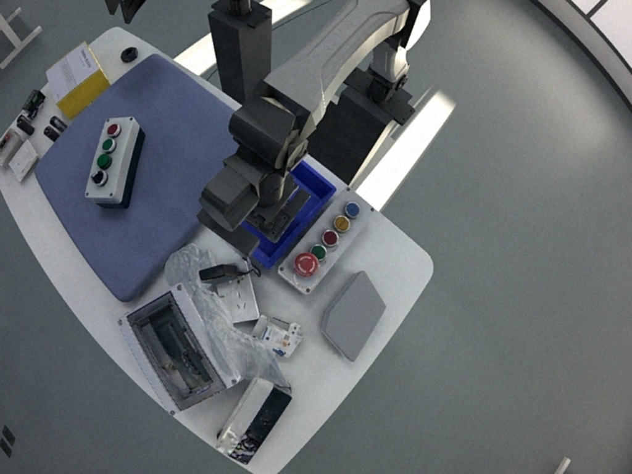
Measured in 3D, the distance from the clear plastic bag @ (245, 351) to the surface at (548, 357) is 188 centimetres.
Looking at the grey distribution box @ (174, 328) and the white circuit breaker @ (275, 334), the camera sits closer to the grey distribution box.
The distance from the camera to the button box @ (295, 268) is 49 centimetres.
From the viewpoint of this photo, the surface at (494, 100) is 170 centimetres away.
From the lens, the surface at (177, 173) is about 54 centimetres away.
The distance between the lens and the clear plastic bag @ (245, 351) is 46 centimetres.
